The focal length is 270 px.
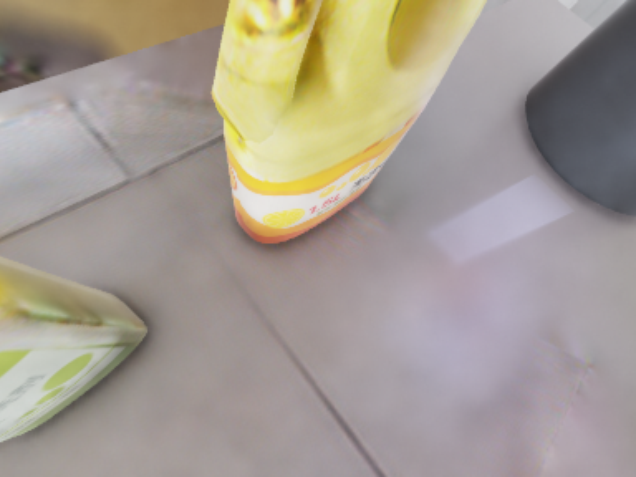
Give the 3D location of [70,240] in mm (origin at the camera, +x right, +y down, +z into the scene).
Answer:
(-197, 2, 211)

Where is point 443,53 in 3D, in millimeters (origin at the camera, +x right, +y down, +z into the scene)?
(64, -95, 138)

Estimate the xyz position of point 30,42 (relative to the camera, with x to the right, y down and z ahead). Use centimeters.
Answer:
(-13.1, -9.0, 12.1)

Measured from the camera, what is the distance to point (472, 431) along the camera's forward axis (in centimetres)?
22.6

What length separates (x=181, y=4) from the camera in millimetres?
150

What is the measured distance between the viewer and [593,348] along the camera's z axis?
0.28m

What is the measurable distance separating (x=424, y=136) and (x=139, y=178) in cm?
32.0

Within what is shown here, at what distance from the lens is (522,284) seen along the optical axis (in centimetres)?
29.0

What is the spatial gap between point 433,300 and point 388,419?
111 millimetres

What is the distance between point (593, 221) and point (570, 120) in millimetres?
132

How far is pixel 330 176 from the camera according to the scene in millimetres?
161

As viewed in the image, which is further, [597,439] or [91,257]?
[597,439]

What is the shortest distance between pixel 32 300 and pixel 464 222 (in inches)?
13.51

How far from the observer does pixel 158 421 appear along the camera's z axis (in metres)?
0.18

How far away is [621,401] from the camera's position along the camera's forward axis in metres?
0.27

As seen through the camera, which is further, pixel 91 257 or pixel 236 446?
pixel 91 257

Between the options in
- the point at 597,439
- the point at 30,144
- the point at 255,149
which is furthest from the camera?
the point at 597,439

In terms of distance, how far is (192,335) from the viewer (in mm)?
206

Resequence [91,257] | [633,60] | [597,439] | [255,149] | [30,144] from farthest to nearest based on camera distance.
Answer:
[633,60], [597,439], [91,257], [30,144], [255,149]

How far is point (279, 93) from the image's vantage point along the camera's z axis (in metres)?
0.10

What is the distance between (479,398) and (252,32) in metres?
0.30

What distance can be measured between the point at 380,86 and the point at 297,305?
173 mm
